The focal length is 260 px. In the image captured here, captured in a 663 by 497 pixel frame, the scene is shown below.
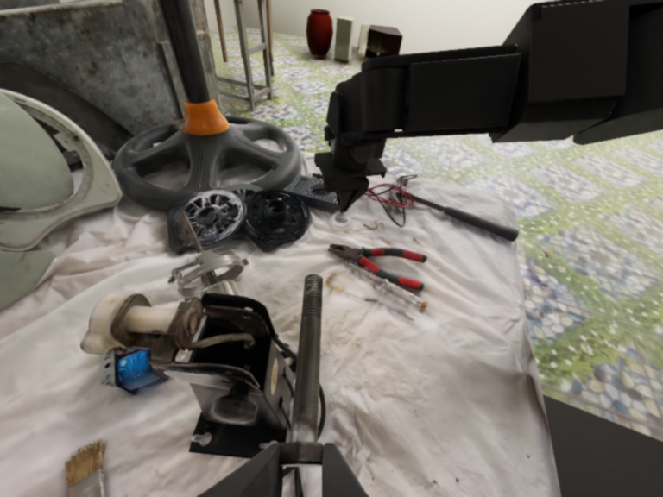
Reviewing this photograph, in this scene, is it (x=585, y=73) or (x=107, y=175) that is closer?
(x=585, y=73)

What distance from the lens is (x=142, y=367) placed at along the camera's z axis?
0.927 ft

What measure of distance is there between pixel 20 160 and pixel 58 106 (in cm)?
17.2

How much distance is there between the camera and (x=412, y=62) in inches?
10.22

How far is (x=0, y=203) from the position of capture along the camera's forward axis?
14.62 inches

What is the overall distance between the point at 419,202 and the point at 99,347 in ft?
1.780

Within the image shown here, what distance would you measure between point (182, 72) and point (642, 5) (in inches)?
24.38

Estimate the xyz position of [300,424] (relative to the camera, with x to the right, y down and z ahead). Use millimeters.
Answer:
(-9, 49, 73)

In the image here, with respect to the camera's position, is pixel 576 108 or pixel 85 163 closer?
pixel 576 108

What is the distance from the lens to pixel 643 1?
21.9cm

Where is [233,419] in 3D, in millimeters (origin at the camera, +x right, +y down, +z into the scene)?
(-66, 115, 175)

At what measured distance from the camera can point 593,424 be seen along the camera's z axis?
0.662m

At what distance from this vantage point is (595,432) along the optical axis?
64.9 cm

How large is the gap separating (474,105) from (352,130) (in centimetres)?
13.0

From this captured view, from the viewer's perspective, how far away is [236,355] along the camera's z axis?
21.1 centimetres

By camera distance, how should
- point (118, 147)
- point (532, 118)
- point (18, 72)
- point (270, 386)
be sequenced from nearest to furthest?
1. point (270, 386)
2. point (532, 118)
3. point (18, 72)
4. point (118, 147)

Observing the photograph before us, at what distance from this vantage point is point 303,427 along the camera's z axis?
7.2 cm

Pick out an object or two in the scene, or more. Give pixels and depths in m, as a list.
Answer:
- round motor cover (212,232): 0.454 m
- long grey bolt (292,452): 0.067 m
- paint brush (92,485): 0.237 m
